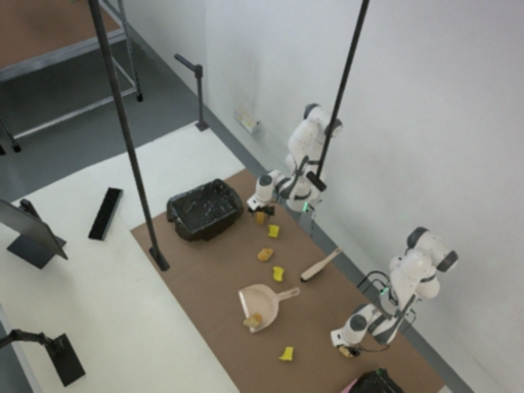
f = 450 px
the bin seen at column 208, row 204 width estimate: 1.3 ft.
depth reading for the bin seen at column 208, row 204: 8.2 ft.
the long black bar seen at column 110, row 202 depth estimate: 8.3 ft.
